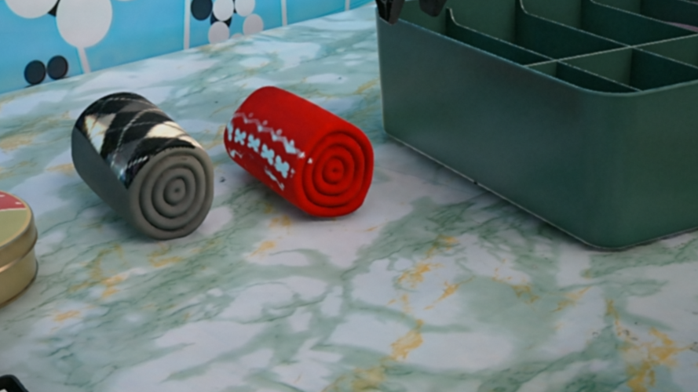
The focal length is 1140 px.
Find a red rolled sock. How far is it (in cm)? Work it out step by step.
Location: (308, 177)
Endpoints: (277, 192), (326, 110)
Apparent size = √((326 − 277)² + (192 − 110)²) = 96 px
Physical size ≈ 5.4 cm
Distance from the camera = focal length × physical size / apparent size = 1140 × 5.4 / 96 = 64.1 cm
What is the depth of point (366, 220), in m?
0.636
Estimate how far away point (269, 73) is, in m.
0.906
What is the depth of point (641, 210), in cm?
58.4
